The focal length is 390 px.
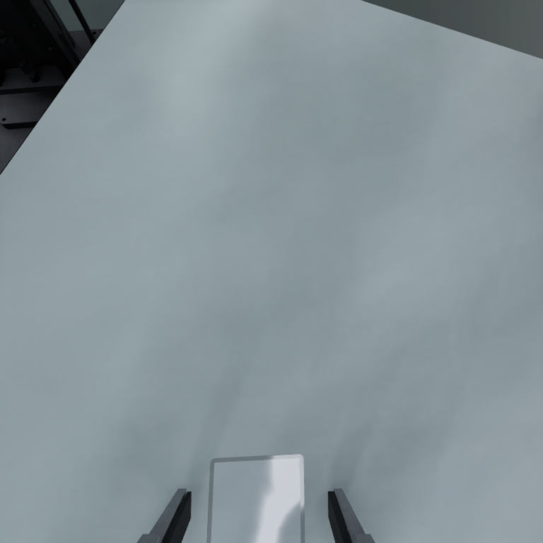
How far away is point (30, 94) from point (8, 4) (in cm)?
16.0

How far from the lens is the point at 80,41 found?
0.709 meters

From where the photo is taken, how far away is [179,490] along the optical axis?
0.617 ft

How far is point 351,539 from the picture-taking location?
0.485 feet

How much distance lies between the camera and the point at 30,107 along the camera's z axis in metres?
0.672

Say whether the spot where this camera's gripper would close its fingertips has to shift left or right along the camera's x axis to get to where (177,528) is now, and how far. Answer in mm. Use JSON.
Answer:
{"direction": "left", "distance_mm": 33}

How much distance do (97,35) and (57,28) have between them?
14.6 centimetres

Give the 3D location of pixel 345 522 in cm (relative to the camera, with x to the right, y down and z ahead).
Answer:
(3.0, 10.3, 16.0)

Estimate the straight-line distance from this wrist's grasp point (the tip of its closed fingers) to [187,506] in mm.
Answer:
34

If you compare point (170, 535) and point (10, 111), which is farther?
point (10, 111)

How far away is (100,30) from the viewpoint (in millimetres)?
734

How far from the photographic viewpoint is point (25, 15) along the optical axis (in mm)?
521

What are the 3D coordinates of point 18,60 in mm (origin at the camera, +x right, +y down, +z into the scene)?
(-388, -324, 596)

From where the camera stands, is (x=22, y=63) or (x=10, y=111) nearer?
(x=22, y=63)

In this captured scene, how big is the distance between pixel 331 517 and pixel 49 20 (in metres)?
0.701

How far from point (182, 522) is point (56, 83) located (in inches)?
27.60

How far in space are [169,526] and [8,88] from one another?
73.5cm

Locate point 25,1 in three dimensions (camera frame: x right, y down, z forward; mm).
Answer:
(-322, -353, 508)

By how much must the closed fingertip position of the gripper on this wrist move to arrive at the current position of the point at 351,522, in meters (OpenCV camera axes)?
(0.039, -0.009, -0.028)

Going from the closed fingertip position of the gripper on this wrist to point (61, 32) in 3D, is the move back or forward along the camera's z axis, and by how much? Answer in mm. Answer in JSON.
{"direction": "forward", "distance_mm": 355}

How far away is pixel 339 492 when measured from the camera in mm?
186

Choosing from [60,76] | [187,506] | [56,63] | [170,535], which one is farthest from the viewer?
[60,76]

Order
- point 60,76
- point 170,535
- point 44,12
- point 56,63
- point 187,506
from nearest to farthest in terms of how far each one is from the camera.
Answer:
point 170,535
point 187,506
point 44,12
point 56,63
point 60,76

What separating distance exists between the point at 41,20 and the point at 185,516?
651 mm

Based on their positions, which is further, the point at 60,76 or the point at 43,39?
the point at 60,76

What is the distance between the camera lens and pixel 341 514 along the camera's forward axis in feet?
0.547

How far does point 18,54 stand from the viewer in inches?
23.16
